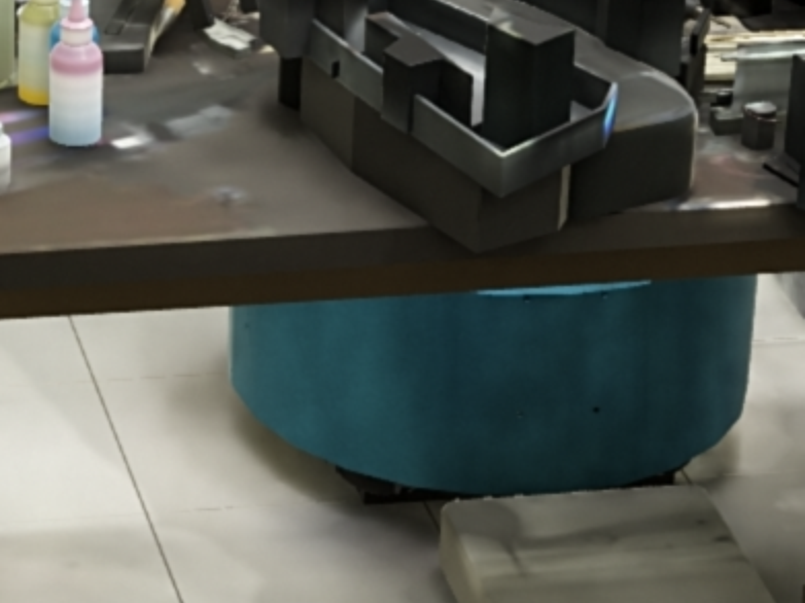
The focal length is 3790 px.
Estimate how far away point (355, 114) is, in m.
2.915
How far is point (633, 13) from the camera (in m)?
2.965
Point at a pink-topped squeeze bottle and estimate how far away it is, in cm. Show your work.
Location: (73, 83)
Endpoints: (49, 71), (102, 71)
Apparent span = 102 - 49 = 53 px
Real span ≈ 4.1 cm
Depth = focal length · real span / apparent span = 3790 · 4.1 / 53 = 293.2 cm
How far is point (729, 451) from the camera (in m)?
4.047
